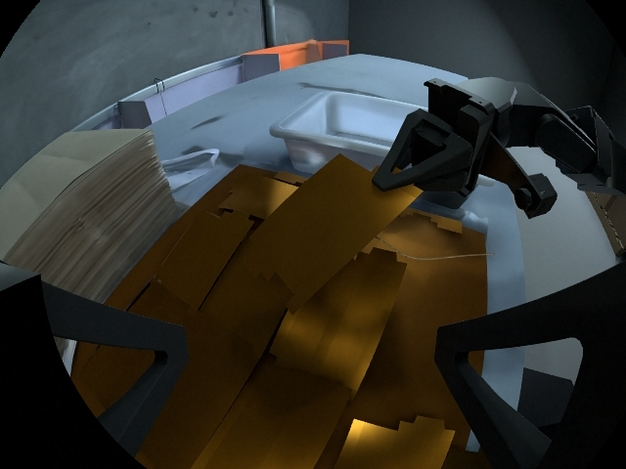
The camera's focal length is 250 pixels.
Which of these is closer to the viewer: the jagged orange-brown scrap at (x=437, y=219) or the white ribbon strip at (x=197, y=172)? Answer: The jagged orange-brown scrap.
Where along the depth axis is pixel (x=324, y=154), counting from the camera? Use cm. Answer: Around 34.9 cm.
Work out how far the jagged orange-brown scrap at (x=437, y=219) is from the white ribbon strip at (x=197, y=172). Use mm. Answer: Around 407 mm.
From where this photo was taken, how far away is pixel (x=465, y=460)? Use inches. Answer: Around 4.4 in.
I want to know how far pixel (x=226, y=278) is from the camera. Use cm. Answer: Around 24.1 cm.
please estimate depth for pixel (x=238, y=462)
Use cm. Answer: Around 12.7 cm.
